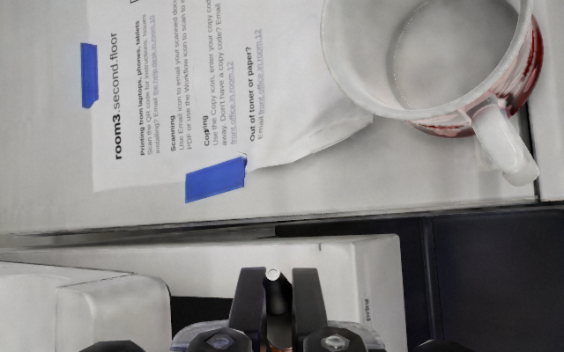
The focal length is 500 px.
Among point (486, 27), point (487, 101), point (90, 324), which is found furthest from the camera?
point (486, 27)

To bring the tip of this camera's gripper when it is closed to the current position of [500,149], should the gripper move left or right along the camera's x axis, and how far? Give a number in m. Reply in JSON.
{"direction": "right", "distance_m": 0.090}

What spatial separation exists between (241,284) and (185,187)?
284mm

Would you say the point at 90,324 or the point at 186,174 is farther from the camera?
the point at 186,174

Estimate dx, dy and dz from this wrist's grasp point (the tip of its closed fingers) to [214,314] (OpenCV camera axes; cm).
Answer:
(-4.8, 6.6, 22.4)

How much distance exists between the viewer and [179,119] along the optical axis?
0.408 m

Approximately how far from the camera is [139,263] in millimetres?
407

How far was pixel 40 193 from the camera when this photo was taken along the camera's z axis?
1.640 feet

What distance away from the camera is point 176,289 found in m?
0.385

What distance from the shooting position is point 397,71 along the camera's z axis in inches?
12.12

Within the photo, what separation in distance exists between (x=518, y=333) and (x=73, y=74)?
46.5cm

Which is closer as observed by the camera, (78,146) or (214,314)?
(214,314)

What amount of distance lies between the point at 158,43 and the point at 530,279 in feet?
1.223

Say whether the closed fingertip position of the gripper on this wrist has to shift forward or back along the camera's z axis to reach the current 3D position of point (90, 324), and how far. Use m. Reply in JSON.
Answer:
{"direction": "forward", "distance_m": 0.037}

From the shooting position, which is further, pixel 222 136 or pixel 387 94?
pixel 222 136

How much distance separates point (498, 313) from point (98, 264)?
347mm

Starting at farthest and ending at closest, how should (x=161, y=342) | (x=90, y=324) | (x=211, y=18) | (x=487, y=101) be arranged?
1. (x=211, y=18)
2. (x=487, y=101)
3. (x=161, y=342)
4. (x=90, y=324)

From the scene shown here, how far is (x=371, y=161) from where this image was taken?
0.323 m

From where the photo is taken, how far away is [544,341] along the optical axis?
41.8cm

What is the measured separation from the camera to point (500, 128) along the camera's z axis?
20.5cm

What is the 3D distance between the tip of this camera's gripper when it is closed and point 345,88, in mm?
122

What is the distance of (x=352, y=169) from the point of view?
329mm

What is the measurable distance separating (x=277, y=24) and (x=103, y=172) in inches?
8.30

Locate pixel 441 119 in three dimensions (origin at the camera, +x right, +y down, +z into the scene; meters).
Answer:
(0.076, -0.027, 0.237)

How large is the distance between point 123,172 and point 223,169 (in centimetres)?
10.9

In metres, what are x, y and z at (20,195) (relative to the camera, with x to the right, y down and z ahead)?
(-0.270, 0.020, 0.516)

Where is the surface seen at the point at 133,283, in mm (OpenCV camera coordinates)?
(-59, 43, 198)
